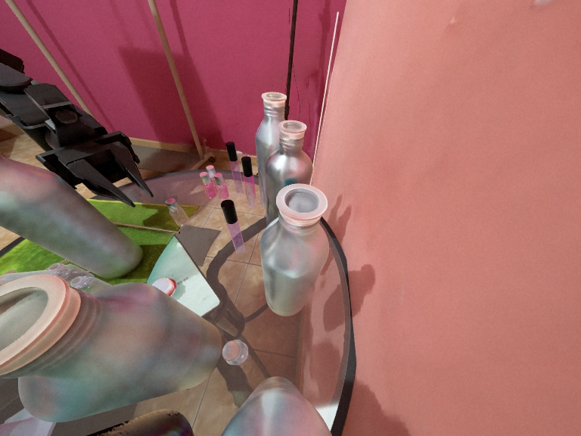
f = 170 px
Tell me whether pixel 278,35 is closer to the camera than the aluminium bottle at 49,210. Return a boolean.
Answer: false
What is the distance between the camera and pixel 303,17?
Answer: 1019 millimetres
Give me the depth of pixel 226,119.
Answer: 1521 millimetres
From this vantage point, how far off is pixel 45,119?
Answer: 247 millimetres
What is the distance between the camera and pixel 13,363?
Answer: 61 millimetres
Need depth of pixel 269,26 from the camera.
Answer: 1064 millimetres
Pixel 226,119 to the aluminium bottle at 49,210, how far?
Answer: 1627 millimetres
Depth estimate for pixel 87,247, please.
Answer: 220 millimetres
